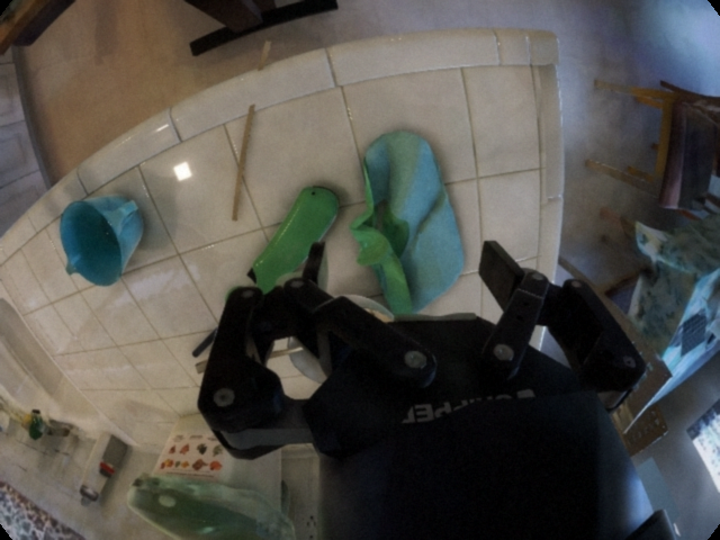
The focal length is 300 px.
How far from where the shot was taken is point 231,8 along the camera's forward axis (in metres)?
0.55

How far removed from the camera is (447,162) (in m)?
0.27

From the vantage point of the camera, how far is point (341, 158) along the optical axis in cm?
26.6

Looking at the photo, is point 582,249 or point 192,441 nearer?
point 192,441

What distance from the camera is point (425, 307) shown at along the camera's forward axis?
36.1 centimetres

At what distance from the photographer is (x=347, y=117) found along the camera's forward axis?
0.812 feet

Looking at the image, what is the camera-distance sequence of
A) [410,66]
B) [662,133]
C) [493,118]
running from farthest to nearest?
[662,133], [493,118], [410,66]

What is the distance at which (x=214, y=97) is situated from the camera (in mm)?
222

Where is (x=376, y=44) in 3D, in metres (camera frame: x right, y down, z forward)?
(0.014, -0.193, 0.210)

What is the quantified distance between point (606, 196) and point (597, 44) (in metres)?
0.81

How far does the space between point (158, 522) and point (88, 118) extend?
5.209 feet

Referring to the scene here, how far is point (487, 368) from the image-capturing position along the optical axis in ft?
0.24

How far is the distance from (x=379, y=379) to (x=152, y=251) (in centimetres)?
33.9

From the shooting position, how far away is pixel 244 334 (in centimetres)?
8.9

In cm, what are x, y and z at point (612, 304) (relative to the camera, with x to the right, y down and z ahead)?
(105.4, 14.3, 95.5)

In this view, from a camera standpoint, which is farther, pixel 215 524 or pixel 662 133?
pixel 662 133
